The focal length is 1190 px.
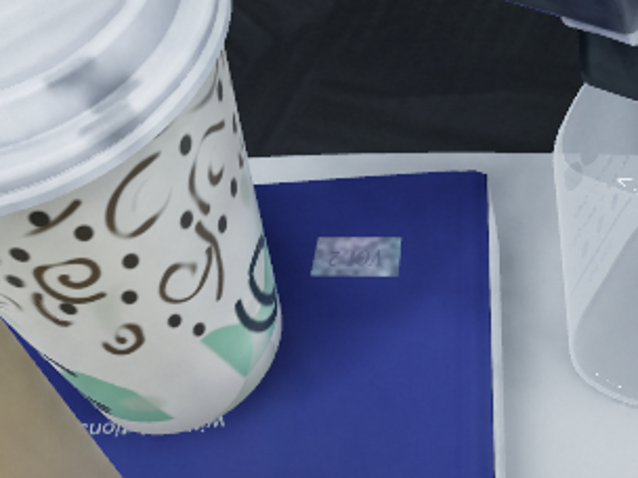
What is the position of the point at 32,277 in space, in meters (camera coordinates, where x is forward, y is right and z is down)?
(0.252, -0.059, 0.008)

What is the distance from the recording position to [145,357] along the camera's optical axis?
0.937 ft

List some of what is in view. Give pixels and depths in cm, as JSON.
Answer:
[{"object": "hand sanitizer pump bottle", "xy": [630, 183], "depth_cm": 26.4}]

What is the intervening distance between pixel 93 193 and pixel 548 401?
172 millimetres

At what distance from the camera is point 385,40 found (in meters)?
1.514

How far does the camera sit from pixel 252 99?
150.1cm

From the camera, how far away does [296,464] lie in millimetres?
308

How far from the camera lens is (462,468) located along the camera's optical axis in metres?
0.298

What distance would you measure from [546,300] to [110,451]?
0.142 m

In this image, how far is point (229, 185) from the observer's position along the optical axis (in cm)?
27.3

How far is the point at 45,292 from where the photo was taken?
0.257 m

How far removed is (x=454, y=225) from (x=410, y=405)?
0.199 ft

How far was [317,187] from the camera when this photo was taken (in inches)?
14.35

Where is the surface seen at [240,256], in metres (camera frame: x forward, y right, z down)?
(0.289, -0.019, 0.004)
